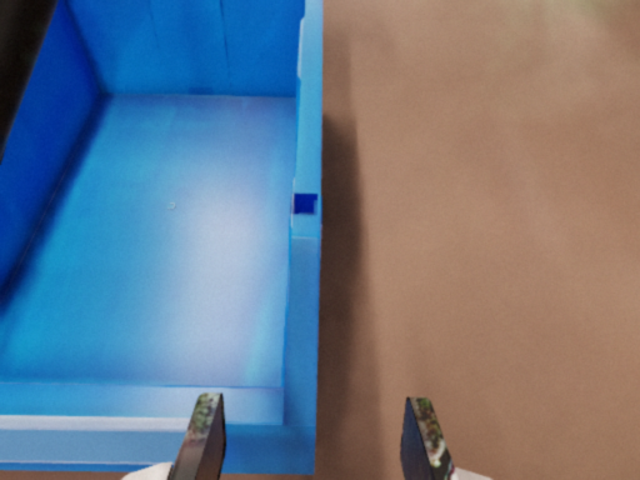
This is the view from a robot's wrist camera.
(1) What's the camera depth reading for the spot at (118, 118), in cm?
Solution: 48.2 centimeters.
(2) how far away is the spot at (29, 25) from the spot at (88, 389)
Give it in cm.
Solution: 22.4 centimeters.
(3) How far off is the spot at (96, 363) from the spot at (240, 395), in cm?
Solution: 14.1 centimeters.
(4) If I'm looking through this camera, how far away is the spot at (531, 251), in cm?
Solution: 39.4 centimeters.
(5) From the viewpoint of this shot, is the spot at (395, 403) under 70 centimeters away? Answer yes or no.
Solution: Yes.
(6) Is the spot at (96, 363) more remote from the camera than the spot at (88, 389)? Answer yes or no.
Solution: Yes.
